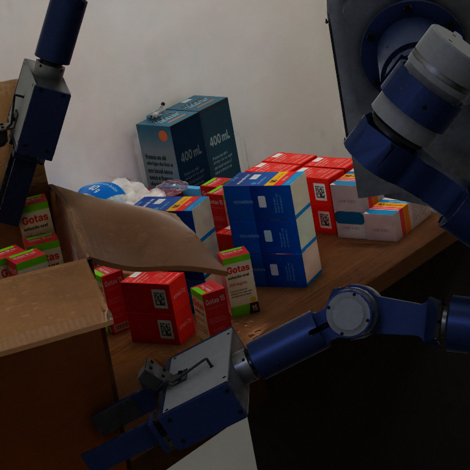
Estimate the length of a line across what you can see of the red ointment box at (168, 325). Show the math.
Physical size ≈ 8.8 cm
Edge pixels: (130, 332), (193, 322)
Apparent size = √((193 - 130)² + (332 - 322)²) = 64 px
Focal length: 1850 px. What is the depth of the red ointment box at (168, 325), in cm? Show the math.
Depth = focal length · physical size / apparent size = 1850 · 8.8 / 64 = 254.4 cm
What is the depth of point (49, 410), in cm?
205.3
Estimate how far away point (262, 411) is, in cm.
320.4
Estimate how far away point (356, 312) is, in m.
1.933
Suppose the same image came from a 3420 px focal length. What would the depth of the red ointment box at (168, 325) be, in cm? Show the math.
Depth = focal length · physical size / apparent size = 3420 · 8.8 / 64 = 470.3 cm
